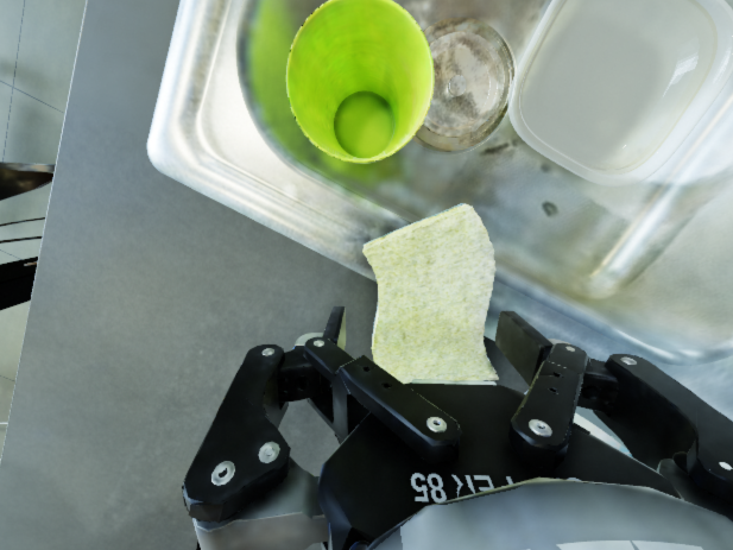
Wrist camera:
- Which is nearer in depth, the yellow sponge seen at <416, 315> or the point at <485, 222>?
[1] the point at <485, 222>
[2] the yellow sponge seen at <416, 315>
- 2
- Which is farther from the spot the photo was taken from, the point at <35, 65> or the point at <379, 491>?
[1] the point at <379, 491>
[2] the point at <35, 65>
- 2
- Ranking the translucent lid seen at <637, 88> and the point at <153, 194> by distance from the camera, which comes out farther?
[1] the translucent lid seen at <637, 88>
[2] the point at <153, 194>
- 1
- How much distance separates the camera from the green cup seen at <376, 106>?
[1] 12.8 cm
[2] 26.3 cm
- 2
- Measure how far the yellow sponge seen at <416, 315> and the translucent lid seen at <637, 88> are from each other.
[1] 88.9 cm
[2] 49.9 cm
[3] 28.0 cm
[4] 158.3 cm
- 3
- What distance is the point at <54, 69> from the camera at?
[1] 53.3 cm
[2] 89.7 cm
- 2
- Compute the depth of the point at <334, 454> in camera coordinates.
[1] 7.1 cm
[2] 13.3 cm
[3] 24.9 cm
[4] 3.8 cm
- 1
